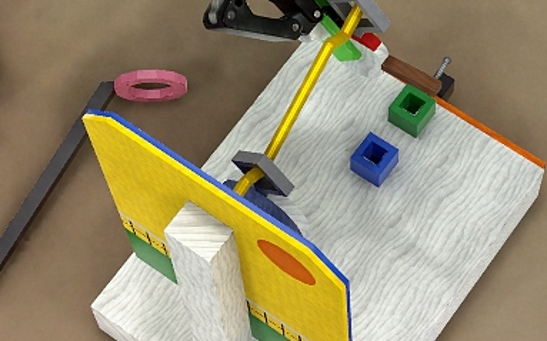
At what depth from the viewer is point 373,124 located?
1.369m

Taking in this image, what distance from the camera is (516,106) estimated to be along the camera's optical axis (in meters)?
1.430

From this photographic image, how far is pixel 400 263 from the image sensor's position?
132.0 cm

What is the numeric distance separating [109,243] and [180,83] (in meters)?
0.145

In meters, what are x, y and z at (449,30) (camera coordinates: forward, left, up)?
(1.462, -0.152, 0.121)

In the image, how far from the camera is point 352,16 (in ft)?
3.538

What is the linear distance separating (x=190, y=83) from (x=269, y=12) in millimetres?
96

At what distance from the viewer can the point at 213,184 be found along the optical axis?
1.013 metres

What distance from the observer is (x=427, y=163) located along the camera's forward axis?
1354 mm

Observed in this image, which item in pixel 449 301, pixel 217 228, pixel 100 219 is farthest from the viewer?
pixel 100 219

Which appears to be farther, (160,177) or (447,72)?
(447,72)

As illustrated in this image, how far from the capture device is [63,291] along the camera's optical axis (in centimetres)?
137.9

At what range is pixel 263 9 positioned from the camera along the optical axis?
147.8 centimetres

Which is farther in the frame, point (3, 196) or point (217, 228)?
point (3, 196)

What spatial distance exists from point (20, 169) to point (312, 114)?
0.833 feet

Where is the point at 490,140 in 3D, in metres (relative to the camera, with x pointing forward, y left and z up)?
(1.359, -0.175, 0.024)

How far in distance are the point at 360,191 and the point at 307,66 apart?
0.121 m
